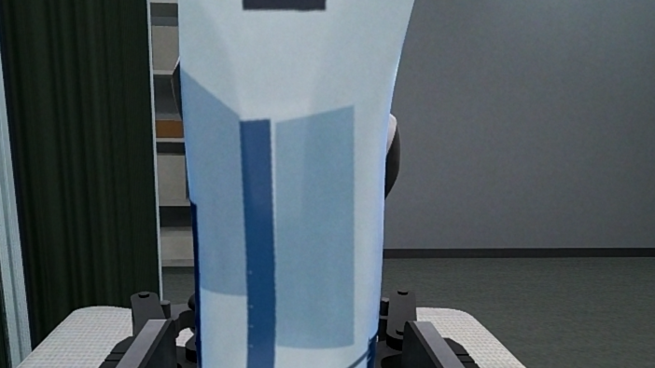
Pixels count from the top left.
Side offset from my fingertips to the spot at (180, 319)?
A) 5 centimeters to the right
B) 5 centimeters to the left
B
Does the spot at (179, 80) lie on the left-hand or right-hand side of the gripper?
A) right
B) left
B
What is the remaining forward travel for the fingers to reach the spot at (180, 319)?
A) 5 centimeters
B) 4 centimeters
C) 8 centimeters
C
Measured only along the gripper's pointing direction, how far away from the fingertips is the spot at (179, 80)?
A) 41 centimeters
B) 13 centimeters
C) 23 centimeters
C
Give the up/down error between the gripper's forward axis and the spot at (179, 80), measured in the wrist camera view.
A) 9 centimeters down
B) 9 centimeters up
B
